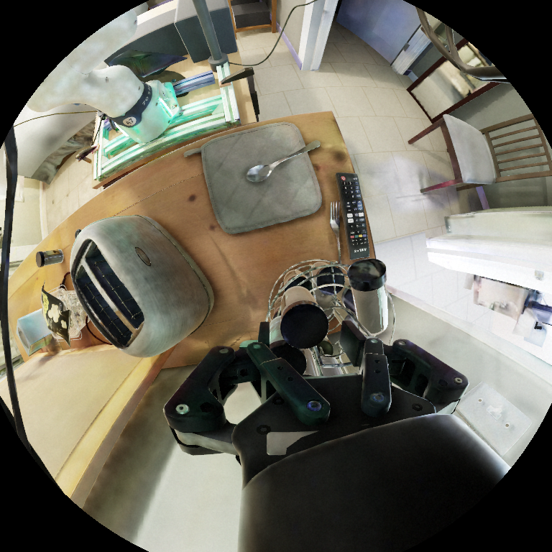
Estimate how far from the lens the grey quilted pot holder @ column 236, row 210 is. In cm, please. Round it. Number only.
38
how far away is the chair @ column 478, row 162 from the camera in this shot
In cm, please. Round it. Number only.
70
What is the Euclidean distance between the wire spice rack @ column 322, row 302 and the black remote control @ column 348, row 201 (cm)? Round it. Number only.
21
